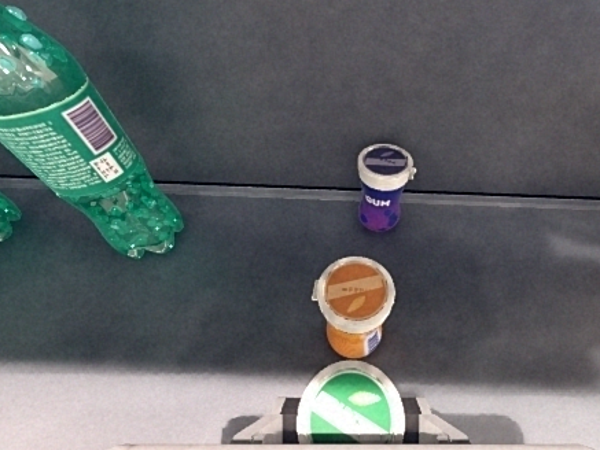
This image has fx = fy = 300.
Figure out whether the purple blue gum jar seen at (x=389, y=183) or the green soda bottle seen at (x=40, y=77) is nearer the camera. Answer in a sentence.
Looking at the green soda bottle seen at (x=40, y=77) and the purple blue gum jar seen at (x=389, y=183), the camera sits closer to the green soda bottle.
The orange gum jar seen at (x=349, y=280) is how far from the camera? Answer in a sentence.
The orange gum jar seen at (x=349, y=280) sits 19.8 cm from the camera.
Give me the depth of pixel (x=488, y=298). Tell me briefly.
Pixel (x=488, y=298) lies at roughly 25.5 cm from the camera.
Could you estimate how far pixel (x=158, y=432) is from the camera? Tell me briefly.
Pixel (x=158, y=432) sits 24.0 cm from the camera.
please estimate depth for pixel (x=451, y=135)
Answer in a sentence.
As far as I can tell, pixel (x=451, y=135) is 27.2 cm from the camera.
How far from the camera would you say pixel (x=73, y=441) is? Tell me briefly.
The depth at pixel (x=73, y=441) is 24.7 cm.
the depth at pixel (x=22, y=398)? Answer in a sentence.
From the viewpoint of this photo, pixel (x=22, y=398) is 27.3 cm away.
Estimate depth: pixel (x=95, y=427). Answer in a sentence.
From the viewpoint of this photo, pixel (x=95, y=427) is 25.0 cm away.
